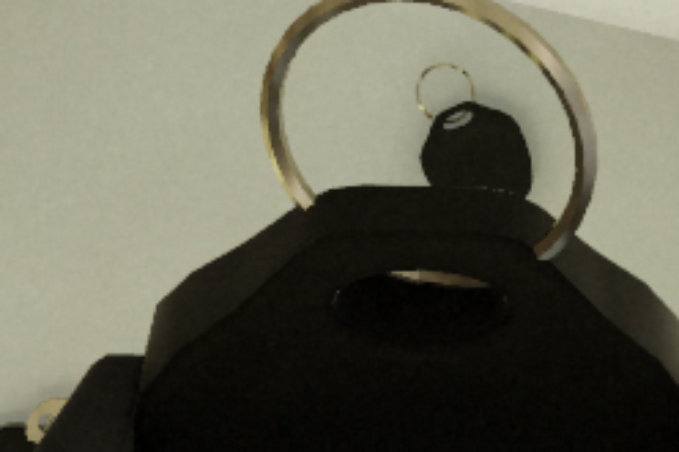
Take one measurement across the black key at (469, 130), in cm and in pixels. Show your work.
True span ≈ 2.8 cm
Edge pixels: (429, 132), (520, 128)
Span in pixels = √((520 − 429)² + (132 − 128)²) = 91 px
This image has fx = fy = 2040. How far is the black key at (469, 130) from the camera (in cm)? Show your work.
Depth = focal length × true span ÷ span in pixels = 2040 × 2.8 ÷ 91 = 62.8 cm
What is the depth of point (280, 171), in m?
0.117
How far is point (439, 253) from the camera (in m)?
0.114
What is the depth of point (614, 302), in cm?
11.7
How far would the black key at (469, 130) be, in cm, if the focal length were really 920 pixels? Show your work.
Depth = focal length × true span ÷ span in pixels = 920 × 2.8 ÷ 91 = 28.3 cm
